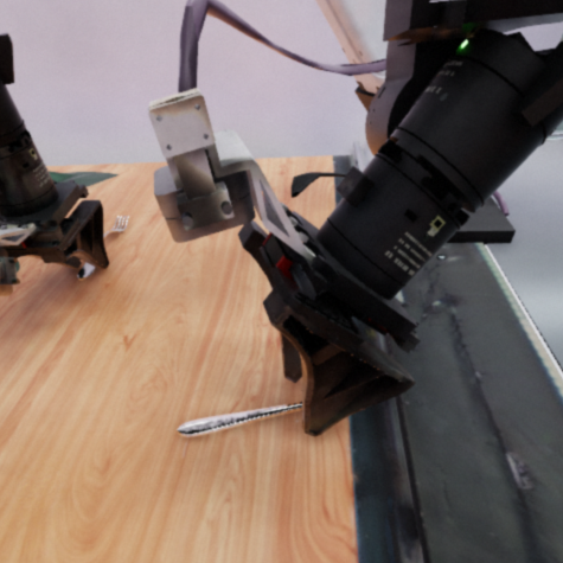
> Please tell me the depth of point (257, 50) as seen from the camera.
Around 78.8 centimetres.
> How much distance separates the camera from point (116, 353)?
Around 34.6 centimetres.
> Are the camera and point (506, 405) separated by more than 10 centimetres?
Yes.
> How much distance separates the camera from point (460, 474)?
Around 23.1 centimetres.
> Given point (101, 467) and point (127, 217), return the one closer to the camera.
Point (101, 467).
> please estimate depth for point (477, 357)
Around 32.0 centimetres.
